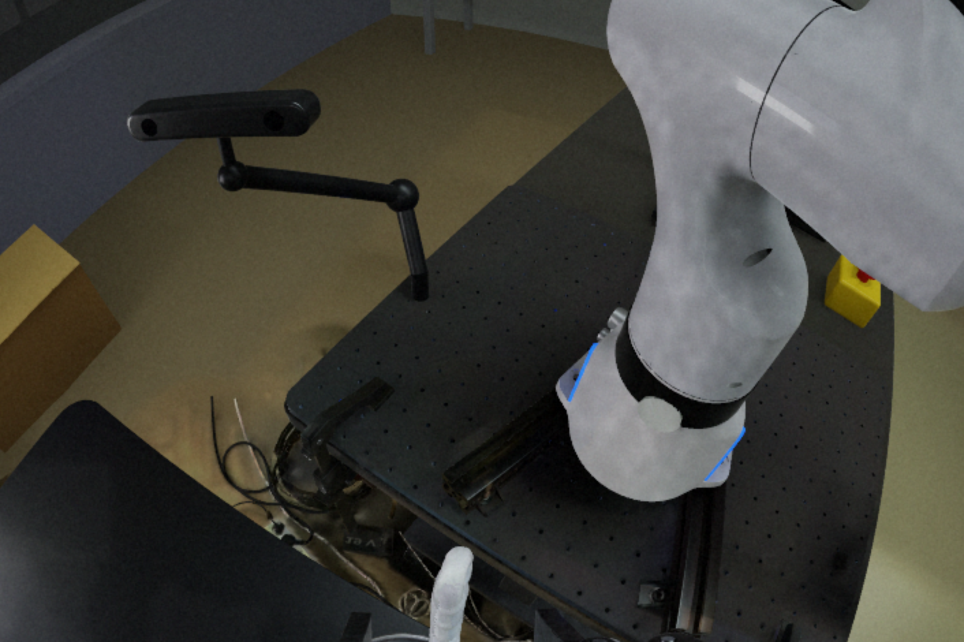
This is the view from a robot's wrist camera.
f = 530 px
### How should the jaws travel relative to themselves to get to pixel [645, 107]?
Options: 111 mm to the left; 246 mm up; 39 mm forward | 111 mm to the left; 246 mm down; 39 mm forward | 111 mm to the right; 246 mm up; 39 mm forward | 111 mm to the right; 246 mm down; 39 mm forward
111 mm to the right; 246 mm up; 39 mm forward

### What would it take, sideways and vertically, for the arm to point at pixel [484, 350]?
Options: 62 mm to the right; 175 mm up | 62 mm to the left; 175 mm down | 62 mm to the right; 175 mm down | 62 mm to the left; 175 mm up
62 mm to the right; 175 mm up

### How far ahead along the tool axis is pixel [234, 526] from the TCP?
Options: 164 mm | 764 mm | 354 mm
354 mm

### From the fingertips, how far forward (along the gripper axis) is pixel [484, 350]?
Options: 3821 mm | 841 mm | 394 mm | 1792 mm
394 mm

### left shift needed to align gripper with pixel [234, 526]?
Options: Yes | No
Yes

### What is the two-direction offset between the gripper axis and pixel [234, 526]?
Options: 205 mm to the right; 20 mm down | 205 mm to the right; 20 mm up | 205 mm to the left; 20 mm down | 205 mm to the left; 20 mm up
205 mm to the left; 20 mm down

